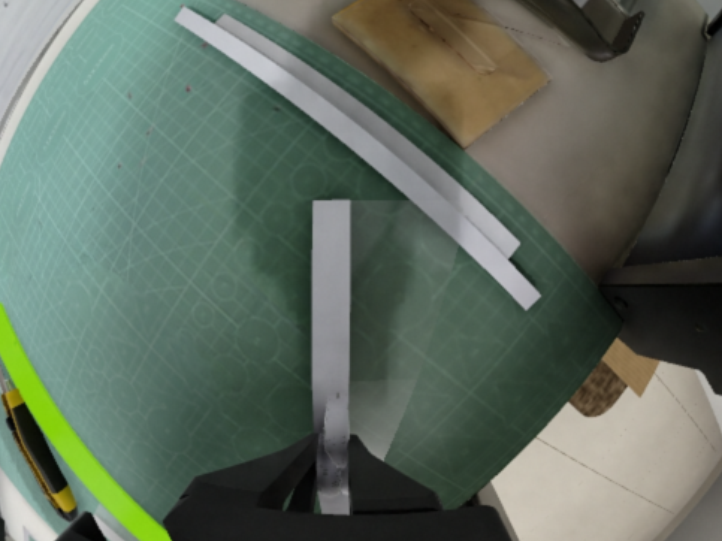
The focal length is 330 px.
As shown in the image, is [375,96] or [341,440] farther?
[375,96]

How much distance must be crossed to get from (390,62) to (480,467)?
0.228 meters

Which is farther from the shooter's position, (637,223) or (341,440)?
(637,223)

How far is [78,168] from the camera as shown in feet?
0.508

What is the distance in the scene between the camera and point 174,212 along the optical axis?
0.156 meters

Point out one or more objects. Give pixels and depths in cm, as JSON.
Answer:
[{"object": "white strip", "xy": [378, 307], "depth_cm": 12.6}, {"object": "light-brown rectangular block", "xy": [458, 78], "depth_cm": 14.1}, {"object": "lime-green strip", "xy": [66, 438], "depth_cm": 17.0}]

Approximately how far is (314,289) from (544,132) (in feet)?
0.472

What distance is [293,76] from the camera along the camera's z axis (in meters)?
0.142

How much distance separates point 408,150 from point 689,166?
0.172m

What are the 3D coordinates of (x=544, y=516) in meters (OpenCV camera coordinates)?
(0.794, 1.069, 1.000)

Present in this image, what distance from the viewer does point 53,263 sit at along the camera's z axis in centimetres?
16.1

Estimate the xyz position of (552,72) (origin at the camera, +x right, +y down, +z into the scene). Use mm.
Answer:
(110, -114, 145)

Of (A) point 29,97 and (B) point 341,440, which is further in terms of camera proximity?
(A) point 29,97

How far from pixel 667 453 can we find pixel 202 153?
6.790 feet

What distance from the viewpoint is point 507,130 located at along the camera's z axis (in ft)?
0.490

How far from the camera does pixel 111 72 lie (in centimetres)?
14.9

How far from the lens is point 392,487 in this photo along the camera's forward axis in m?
0.065

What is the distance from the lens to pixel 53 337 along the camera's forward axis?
0.166 metres
